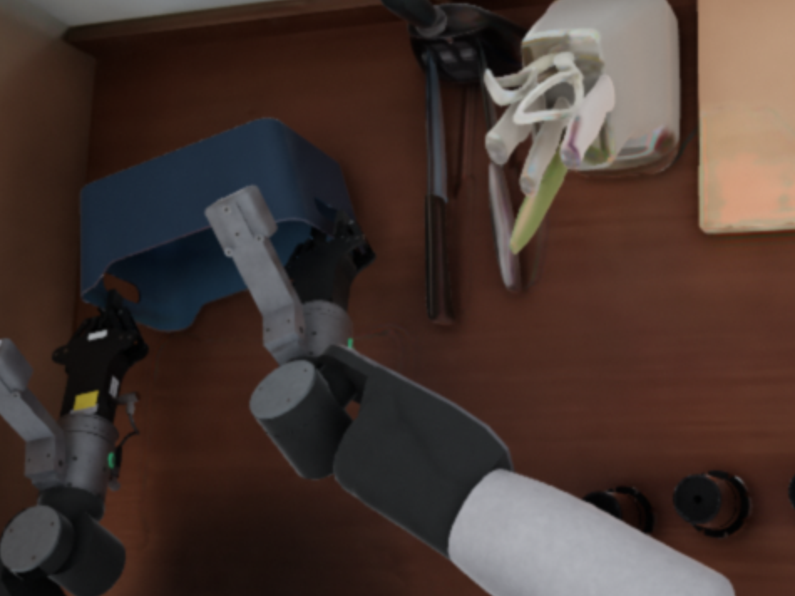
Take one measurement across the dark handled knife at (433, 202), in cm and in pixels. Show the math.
Actual size ≈ 24.7 cm
Edges: (426, 64), (441, 324)
Size in pixels = sqrt((441 - 426)^2 + (324 - 64)^2) = 260 px
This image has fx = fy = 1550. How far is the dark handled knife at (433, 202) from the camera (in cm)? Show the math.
Distance = focal length * actual size / size in pixels = 1550 * 24.7 / 260 = 147.2 cm
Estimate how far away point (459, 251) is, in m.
1.487
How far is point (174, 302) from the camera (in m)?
1.578
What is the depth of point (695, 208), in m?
1.413
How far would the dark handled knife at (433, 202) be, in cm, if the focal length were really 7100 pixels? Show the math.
Distance = focal length * actual size / size in pixels = 7100 * 24.7 / 260 = 674.5 cm
